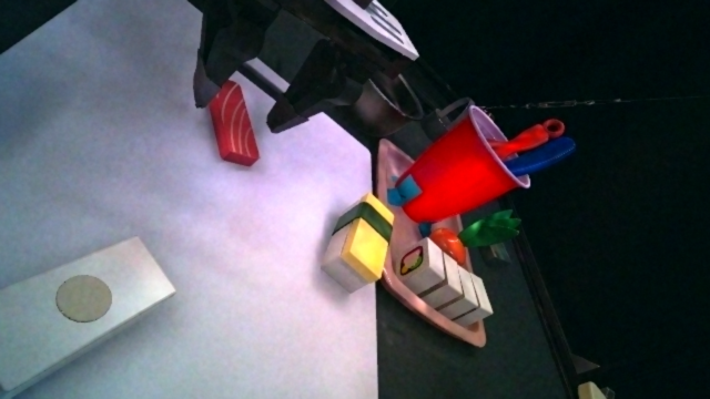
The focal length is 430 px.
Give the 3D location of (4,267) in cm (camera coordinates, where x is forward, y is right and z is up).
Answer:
(16.8, -13.8, -2.7)

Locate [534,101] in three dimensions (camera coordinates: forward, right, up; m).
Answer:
(0.876, 0.368, 0.202)

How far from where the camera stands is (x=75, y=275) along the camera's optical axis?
0.165 meters

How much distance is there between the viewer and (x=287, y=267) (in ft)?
0.923

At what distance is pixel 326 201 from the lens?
0.357 m

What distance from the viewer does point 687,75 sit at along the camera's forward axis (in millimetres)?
652

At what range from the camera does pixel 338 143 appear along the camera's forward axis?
1.407 feet

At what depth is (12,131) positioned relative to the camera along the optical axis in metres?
0.199

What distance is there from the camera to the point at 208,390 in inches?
7.85

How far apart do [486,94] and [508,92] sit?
0.046 m

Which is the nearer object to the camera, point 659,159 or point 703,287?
point 703,287

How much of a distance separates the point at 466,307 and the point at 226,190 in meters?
0.232

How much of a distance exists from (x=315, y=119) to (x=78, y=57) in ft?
0.692

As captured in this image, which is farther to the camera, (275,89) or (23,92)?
(275,89)

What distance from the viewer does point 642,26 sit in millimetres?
768

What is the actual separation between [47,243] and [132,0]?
21.4 centimetres

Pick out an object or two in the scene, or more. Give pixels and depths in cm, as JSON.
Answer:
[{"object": "red party cup", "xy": [467, 169], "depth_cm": 40.6}, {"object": "white sushi slice", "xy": [425, 268], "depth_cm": 35.1}, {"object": "toy egg sushi", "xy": [372, 233], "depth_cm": 31.6}, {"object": "toy salmon slice", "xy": [232, 134], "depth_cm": 29.5}, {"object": "orange toy leafy produce", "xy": [455, 243], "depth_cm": 42.1}]

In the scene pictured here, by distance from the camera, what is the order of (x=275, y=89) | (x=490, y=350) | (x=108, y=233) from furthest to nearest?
(x=490, y=350)
(x=275, y=89)
(x=108, y=233)
